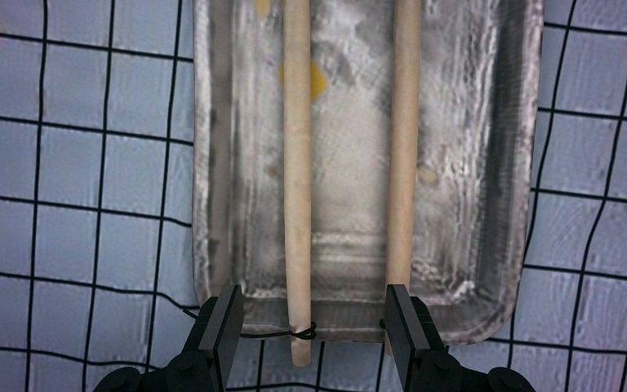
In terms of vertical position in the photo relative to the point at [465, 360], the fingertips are further up.
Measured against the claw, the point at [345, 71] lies right.
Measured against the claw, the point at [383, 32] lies right.
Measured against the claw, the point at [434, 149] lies right.
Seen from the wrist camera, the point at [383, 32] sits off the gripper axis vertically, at 11.2 cm up.
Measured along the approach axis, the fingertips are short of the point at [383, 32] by 9.6 cm.
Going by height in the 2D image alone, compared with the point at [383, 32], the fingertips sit lower.
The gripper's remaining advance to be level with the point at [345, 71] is 8.9 cm.
